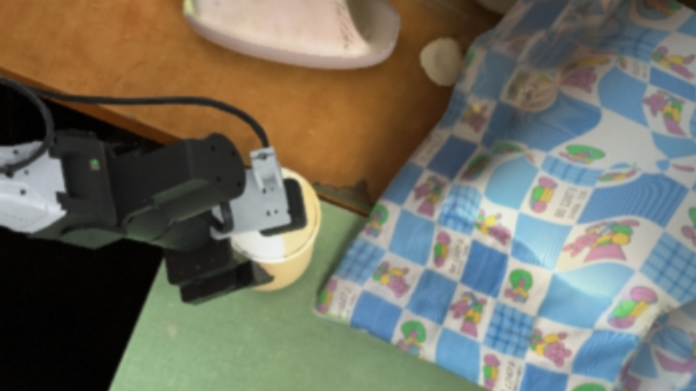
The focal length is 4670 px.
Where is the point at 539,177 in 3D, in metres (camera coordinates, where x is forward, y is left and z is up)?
(3.900, -0.160, 0.015)

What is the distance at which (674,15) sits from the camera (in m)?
3.960

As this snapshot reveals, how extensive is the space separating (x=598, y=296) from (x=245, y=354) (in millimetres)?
318

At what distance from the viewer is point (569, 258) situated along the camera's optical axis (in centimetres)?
388.3

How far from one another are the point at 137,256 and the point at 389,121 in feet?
2.520

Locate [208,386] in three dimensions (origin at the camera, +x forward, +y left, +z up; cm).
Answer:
(397.4, 11.9, -16.3)

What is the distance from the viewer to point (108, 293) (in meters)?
4.774

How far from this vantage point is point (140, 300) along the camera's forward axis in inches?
187.93

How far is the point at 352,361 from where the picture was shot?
3987 millimetres

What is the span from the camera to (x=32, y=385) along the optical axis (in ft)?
15.552

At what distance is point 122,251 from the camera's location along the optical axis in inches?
188.50

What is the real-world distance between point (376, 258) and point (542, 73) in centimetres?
21.3

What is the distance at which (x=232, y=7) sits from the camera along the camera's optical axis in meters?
4.046

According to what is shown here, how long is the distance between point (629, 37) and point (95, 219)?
513 mm

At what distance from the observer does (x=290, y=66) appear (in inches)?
160.74

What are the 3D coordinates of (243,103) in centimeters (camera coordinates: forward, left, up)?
(407.0, 9.1, 8.0)
